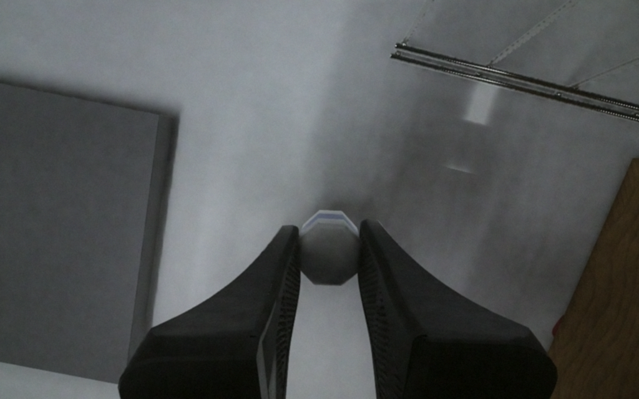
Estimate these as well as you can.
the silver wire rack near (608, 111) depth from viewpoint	0.153m.
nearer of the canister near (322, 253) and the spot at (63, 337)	The canister near (322, 253).
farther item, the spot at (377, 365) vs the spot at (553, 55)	The spot at (553, 55).
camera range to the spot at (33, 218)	0.154m.
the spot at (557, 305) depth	0.169m.
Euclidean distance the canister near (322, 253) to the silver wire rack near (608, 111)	0.146m.
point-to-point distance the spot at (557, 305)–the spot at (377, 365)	0.128m.
